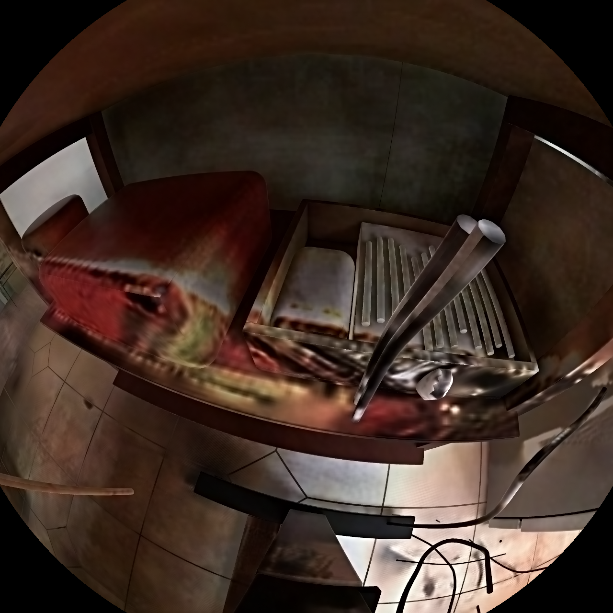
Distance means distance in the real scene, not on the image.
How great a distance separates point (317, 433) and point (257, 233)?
496 millimetres

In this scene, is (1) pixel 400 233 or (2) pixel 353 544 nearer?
(1) pixel 400 233

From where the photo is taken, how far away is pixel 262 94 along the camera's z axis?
1.212ft

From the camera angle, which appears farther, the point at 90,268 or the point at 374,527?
the point at 374,527

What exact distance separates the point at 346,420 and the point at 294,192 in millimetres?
507

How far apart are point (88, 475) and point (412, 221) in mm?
1286

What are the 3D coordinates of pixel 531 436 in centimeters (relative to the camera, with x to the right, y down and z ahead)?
(64.5, 37.2, 41.7)

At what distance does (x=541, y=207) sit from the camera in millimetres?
260

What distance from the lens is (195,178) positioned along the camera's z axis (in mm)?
339

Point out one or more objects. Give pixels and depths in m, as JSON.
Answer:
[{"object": "red-brown box", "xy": [187, 275], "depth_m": 0.212}]

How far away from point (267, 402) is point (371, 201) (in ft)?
1.593

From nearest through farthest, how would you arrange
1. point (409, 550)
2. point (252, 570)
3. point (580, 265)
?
point (580, 265) → point (252, 570) → point (409, 550)

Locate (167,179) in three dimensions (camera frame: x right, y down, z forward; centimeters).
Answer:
(-25.3, -23.2, 35.5)

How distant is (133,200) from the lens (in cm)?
30.9

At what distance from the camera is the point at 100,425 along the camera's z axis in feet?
2.087

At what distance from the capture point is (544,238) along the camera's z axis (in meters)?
0.261

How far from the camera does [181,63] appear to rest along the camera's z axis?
21.0 cm

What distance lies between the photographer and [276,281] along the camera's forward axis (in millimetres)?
291
